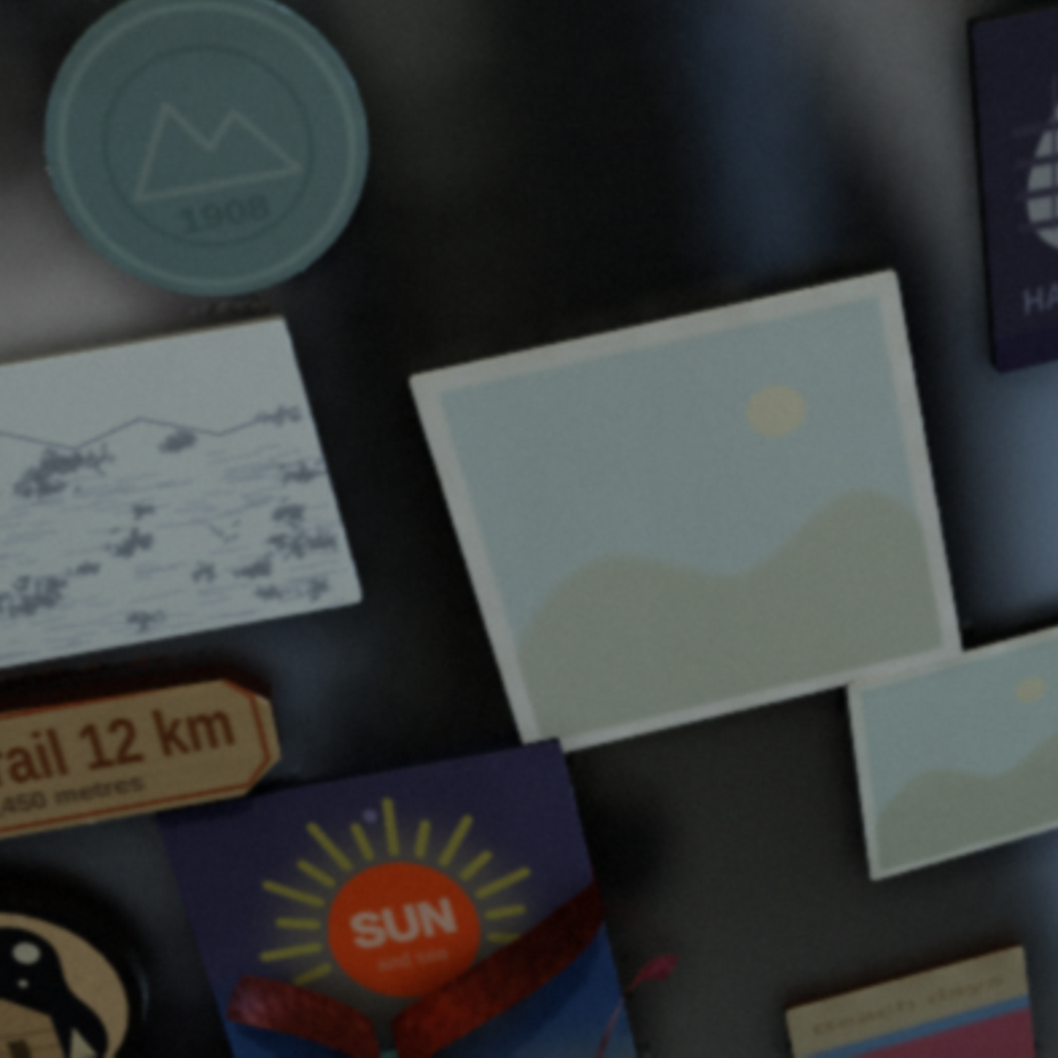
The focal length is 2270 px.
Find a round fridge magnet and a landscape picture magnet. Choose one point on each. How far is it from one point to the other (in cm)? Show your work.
Round fridge magnet: at (230, 135), depth ≈ 40.5 cm
Landscape picture magnet: at (693, 467), depth ≈ 45.8 cm
Offset across the image ≈ 9.9 cm
Depth offset = 45.8 - 40.5 = 5.3 cm
Distance = √(offset across the image² + depth offset²) = √(9.9² + 5.3²) = 11.2 cm
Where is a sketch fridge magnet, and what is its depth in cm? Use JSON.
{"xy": [33, 453], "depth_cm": 42.9}
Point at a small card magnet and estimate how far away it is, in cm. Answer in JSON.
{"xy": [965, 749], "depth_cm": 51.0}
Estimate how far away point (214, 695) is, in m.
0.46
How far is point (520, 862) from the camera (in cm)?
49.6
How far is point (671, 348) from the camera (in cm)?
44.4
